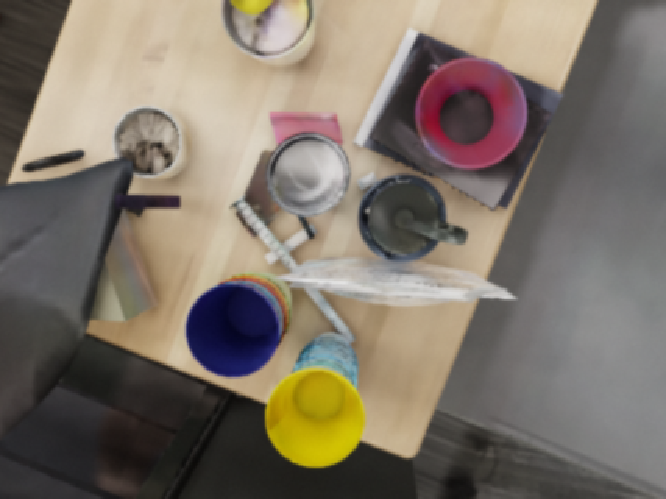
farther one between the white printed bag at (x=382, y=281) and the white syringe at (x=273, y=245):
The white syringe.
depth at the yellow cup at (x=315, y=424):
0.82 metres.
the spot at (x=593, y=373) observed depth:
2.08 metres.
